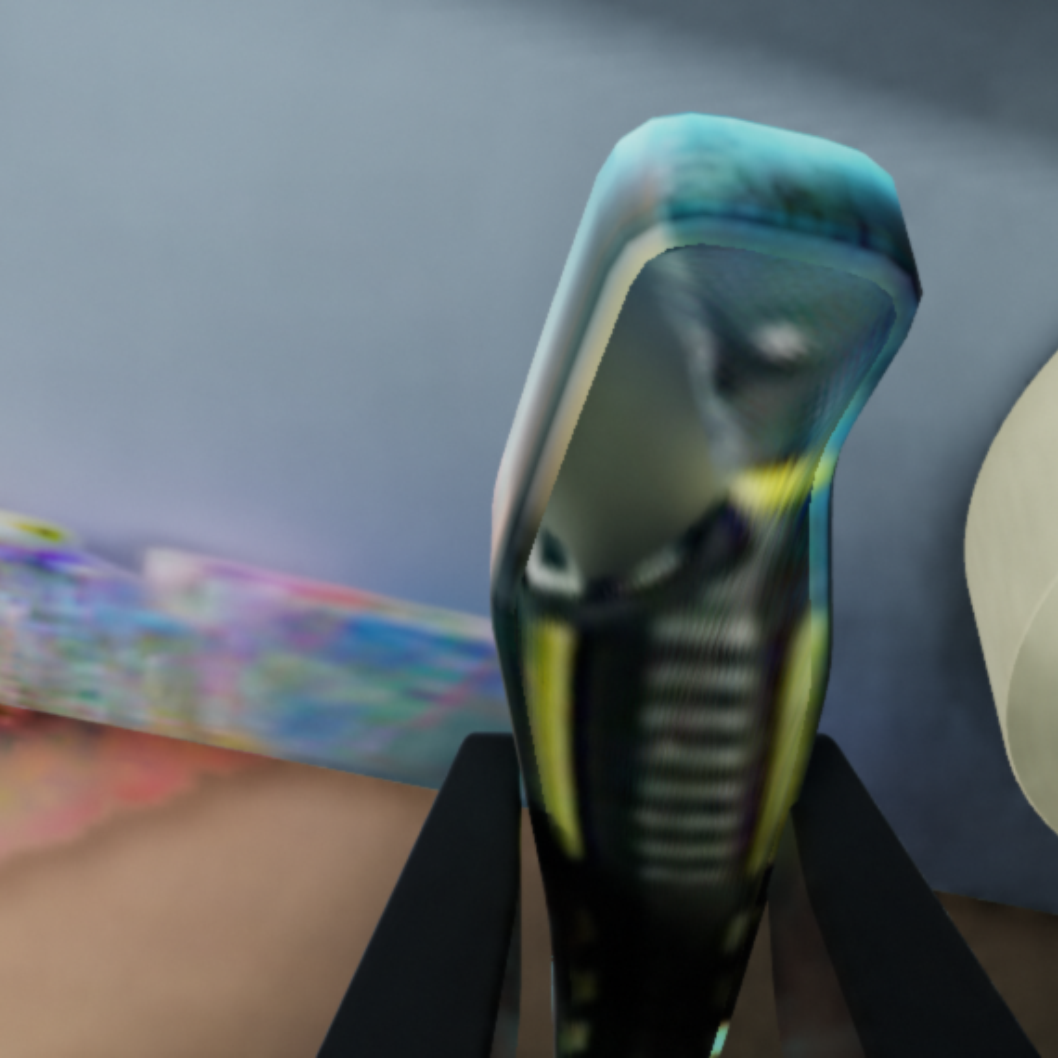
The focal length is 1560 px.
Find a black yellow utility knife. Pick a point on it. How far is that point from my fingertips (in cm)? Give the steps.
Where the fingertips would meet: at (620, 771), depth ~ 11.8 cm
Black yellow utility knife: at (626, 485), depth ~ 8.2 cm
Ahead = object depth - fingertip depth = 8.2 - 11.8 = -3.6 cm
Right of the fingertips ~ -0.2 cm
Down from the fingertips ~ -2.2 cm
Straight-line distance = sqrt(ahead**2 + right**2 + down**2) = sqrt((-3.6)**2 + (-0.2)**2 + (-2.2)**2) = 4.2 cm
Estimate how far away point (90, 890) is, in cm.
20.2
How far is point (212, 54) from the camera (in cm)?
14.5
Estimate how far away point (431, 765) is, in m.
0.22
